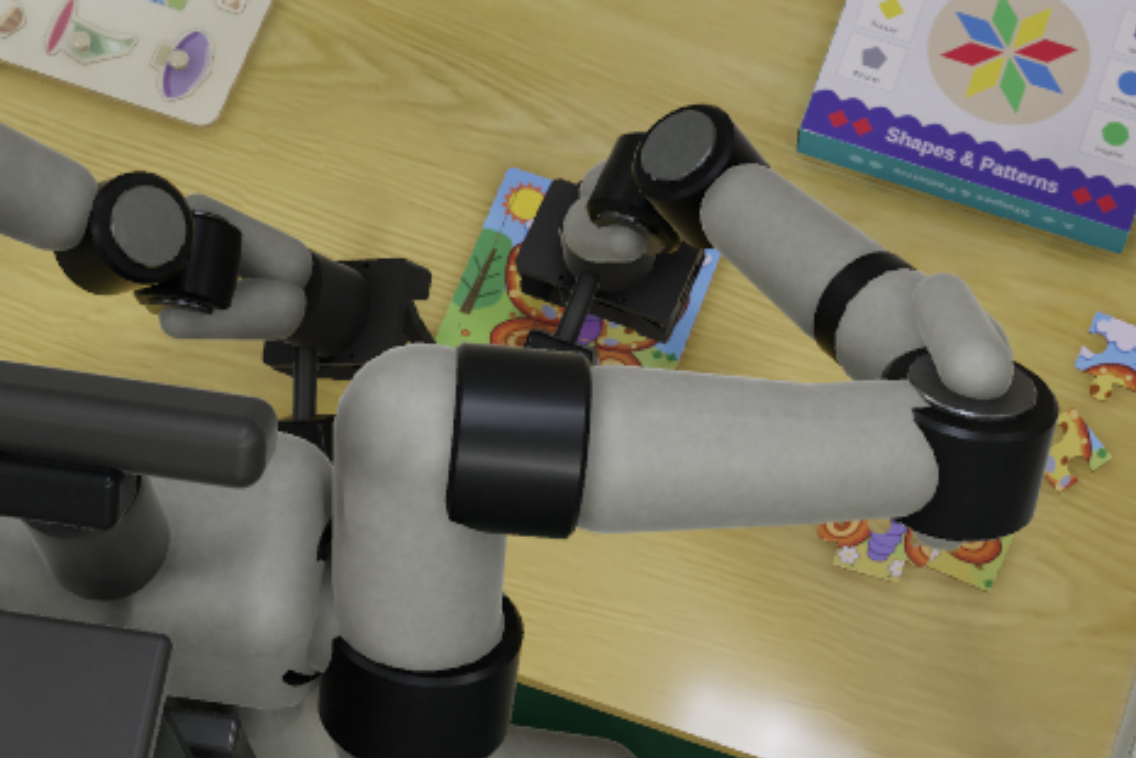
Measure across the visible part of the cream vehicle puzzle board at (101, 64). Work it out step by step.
Real span ≈ 15.2 cm
Opposite edges: (7, 64), (243, 64)
Apparent span = 243 − 7 = 236 px
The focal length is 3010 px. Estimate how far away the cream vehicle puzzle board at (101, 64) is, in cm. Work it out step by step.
Distance = focal length × real span / apparent span = 3010 × 15.2 / 236 = 193.9 cm
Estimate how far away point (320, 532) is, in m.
1.447
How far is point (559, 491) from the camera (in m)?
1.373
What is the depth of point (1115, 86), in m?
1.960
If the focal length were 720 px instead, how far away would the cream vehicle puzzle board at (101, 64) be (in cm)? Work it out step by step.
Distance = focal length × real span / apparent span = 720 × 15.2 / 236 = 46.4 cm
